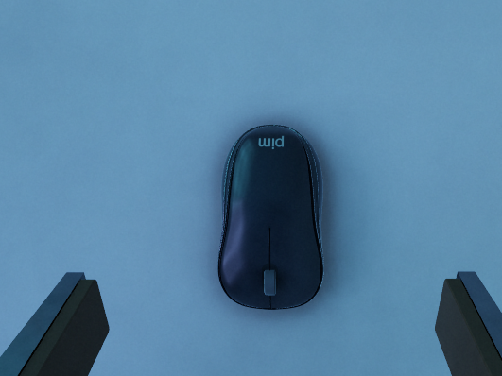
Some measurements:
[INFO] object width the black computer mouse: 0.052 meters
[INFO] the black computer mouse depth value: 0.233 meters
